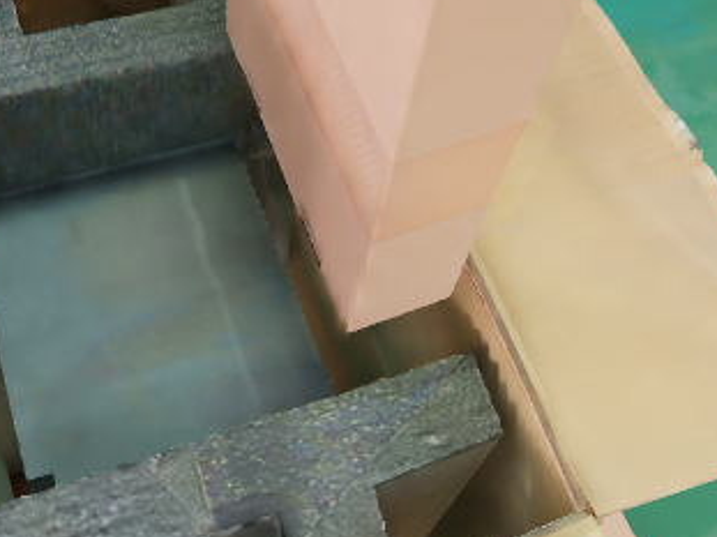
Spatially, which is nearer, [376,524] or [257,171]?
[376,524]

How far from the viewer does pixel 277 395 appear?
1.716ft

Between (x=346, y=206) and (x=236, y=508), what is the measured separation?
134 mm

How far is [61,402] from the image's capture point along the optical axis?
1.652 ft

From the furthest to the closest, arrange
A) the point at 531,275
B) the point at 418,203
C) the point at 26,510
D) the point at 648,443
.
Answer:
the point at 531,275 > the point at 648,443 > the point at 26,510 > the point at 418,203

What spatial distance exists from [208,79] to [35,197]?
125 millimetres

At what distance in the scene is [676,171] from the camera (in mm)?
490

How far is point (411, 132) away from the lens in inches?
11.50

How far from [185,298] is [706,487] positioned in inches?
33.46

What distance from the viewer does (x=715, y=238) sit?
0.47m

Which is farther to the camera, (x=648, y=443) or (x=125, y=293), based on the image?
(x=125, y=293)

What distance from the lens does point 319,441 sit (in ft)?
1.38

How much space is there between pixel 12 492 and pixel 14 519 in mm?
582

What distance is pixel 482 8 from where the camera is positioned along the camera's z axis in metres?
0.25

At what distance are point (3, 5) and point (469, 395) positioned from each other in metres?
0.32

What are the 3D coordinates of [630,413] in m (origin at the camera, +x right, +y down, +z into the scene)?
(0.114, 0.061, 0.422)

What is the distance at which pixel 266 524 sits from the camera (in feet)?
1.35

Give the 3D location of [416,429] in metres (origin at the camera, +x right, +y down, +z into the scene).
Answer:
(0.025, 0.070, 0.430)

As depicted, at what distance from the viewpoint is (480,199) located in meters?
0.36

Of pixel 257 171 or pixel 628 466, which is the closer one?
pixel 628 466

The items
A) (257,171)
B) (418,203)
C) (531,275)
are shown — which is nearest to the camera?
(418,203)

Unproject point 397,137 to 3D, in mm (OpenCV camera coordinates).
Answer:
(12, -40, 293)

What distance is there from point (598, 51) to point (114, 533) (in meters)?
0.34
